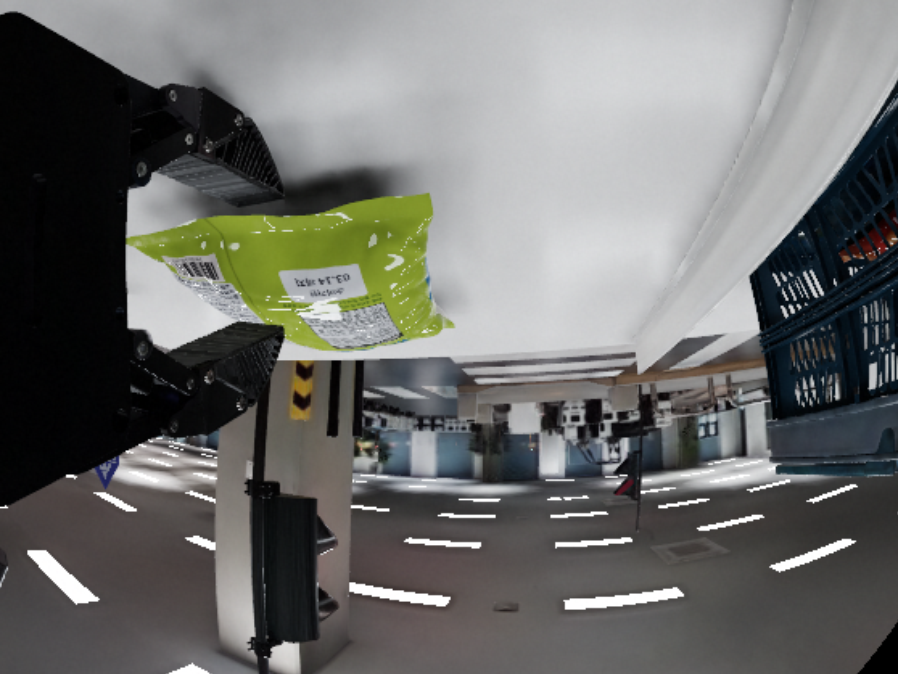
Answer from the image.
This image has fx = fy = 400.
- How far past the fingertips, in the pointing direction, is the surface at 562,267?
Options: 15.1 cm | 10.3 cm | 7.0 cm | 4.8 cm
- 10.3 cm
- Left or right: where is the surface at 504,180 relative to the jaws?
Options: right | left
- right
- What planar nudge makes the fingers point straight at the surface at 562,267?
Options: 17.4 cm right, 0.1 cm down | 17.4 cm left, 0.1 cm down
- 17.4 cm right, 0.1 cm down
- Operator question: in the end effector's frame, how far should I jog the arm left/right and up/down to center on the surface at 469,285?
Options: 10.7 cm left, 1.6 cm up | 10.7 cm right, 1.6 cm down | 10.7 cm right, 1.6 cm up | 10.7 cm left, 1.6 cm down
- 10.7 cm right, 1.6 cm down
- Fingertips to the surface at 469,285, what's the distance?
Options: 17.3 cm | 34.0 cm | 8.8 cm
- 17.3 cm
